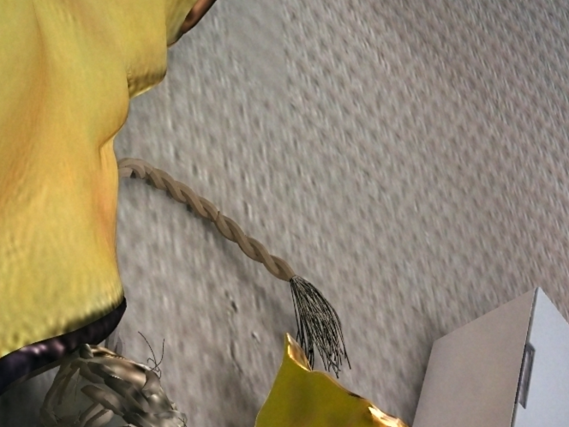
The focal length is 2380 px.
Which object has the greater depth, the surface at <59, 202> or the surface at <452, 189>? surface at <452, 189>
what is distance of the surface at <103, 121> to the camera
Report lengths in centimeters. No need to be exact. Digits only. 58
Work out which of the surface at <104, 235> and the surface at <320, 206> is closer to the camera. surface at <104, 235>
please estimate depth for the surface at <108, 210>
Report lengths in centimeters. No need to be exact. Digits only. 57
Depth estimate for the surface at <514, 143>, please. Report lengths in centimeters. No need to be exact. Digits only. 87
